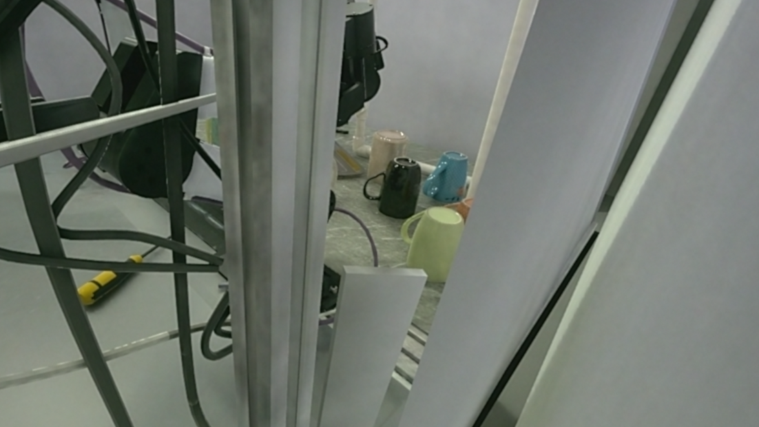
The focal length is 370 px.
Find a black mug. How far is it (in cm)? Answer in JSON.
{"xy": [391, 195], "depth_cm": 75.5}
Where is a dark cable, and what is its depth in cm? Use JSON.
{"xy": [84, 173], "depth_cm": 13.0}
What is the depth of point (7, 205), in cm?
68.7
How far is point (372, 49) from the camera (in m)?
0.497
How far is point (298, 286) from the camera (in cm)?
16.4
